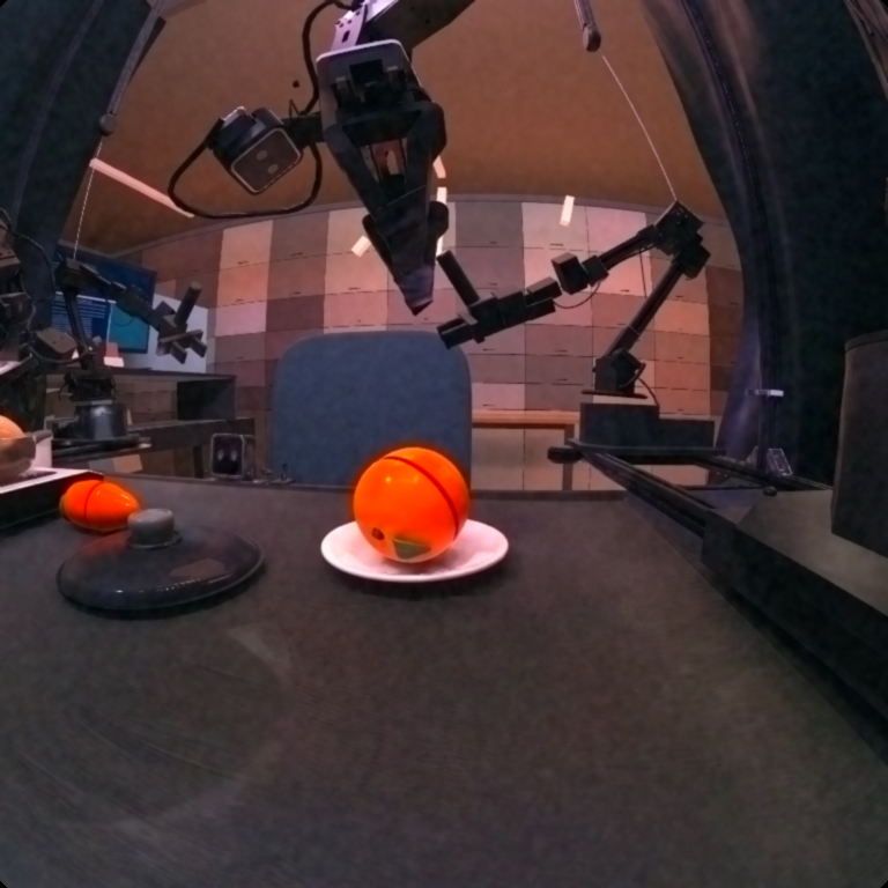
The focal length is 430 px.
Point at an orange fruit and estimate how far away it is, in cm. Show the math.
Pixel: (411, 498)
Opposite edges: (363, 475), (440, 552)
Span in pixels = sqrt((440 - 363)**2 + (552 - 475)**2) = 109 px
Real span ~ 5.3 cm
Depth = focal length * real span / span in pixels = 430 * 5.3 / 109 = 20.9 cm
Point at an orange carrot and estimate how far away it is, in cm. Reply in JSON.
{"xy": [75, 508], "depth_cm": 21.7}
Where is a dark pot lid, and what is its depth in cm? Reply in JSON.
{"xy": [189, 557], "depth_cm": 17.4}
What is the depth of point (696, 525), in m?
0.256
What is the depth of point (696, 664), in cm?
11.7
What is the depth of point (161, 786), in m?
0.062
